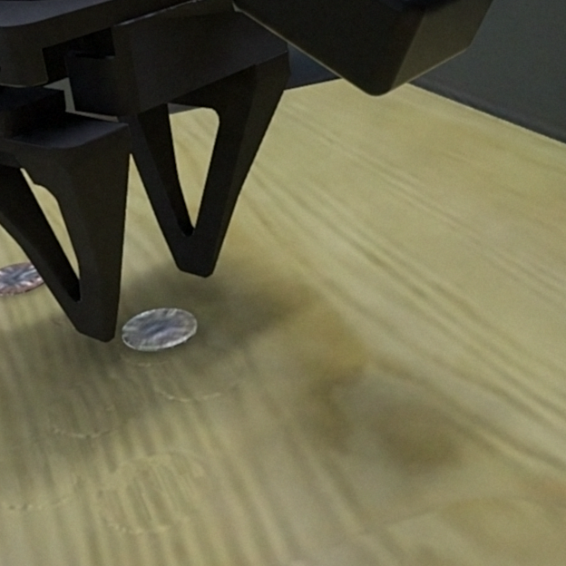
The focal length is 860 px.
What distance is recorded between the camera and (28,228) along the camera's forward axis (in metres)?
0.245

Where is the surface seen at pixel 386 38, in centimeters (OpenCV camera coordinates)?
(1.9, -4.6, 16.1)

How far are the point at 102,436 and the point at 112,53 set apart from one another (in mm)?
104

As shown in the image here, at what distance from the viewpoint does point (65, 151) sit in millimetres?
196

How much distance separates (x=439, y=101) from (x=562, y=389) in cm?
28.5

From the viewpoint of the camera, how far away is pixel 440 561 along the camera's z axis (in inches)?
7.40

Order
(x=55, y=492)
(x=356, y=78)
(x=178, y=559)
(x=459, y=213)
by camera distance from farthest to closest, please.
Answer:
(x=459, y=213)
(x=55, y=492)
(x=178, y=559)
(x=356, y=78)

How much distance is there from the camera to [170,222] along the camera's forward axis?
28.8 cm

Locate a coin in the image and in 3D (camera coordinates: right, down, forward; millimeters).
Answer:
(20, 282), at (-101, 0, 323)

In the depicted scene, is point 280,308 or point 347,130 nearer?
point 280,308

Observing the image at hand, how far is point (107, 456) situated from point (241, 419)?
38 mm

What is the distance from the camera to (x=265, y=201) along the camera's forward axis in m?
0.381

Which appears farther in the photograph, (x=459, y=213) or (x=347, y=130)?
(x=347, y=130)

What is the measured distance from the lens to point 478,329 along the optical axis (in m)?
0.271

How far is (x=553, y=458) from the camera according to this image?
0.707ft

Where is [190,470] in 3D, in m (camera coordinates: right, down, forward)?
(-0.024, 0.049, 0.221)

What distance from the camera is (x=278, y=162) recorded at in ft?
1.393

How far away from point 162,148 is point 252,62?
0.057 metres
